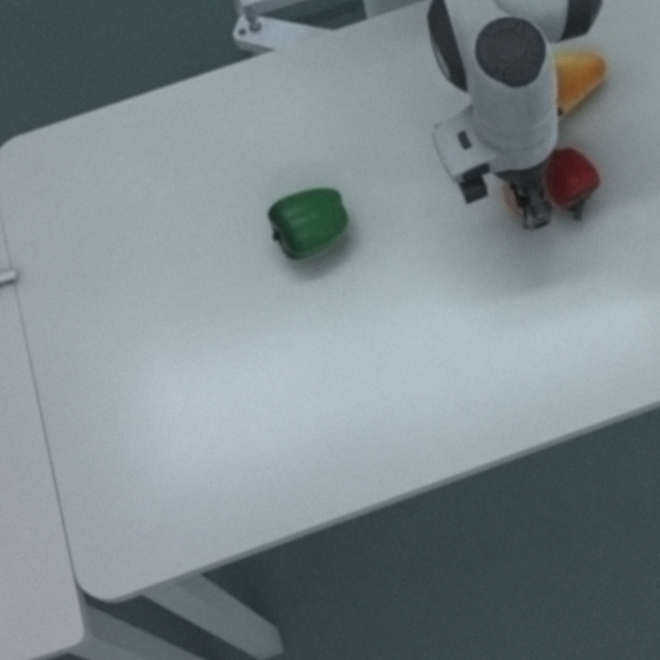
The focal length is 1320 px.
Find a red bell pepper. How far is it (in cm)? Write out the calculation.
Position in the image: (573, 186)
Opposite edges: (554, 207), (583, 154)
Size in pixels = √((583 − 554)² + (207 − 154)²) = 60 px
Physical size ≈ 7.0 cm
Distance = focal length × physical size / size in pixels = 1320 × 7.0 / 60 = 154.0 cm
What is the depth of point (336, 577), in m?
2.23
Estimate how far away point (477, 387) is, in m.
1.49
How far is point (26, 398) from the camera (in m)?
1.52
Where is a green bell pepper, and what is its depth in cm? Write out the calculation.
Position in the image: (297, 230)
Opposite edges: (272, 235), (346, 210)
Size in pixels = √((346 − 272)² + (235 − 210)²) = 78 px
Physical size ≈ 9.0 cm
Distance = focal length × physical size / size in pixels = 1320 × 9.0 / 78 = 152.3 cm
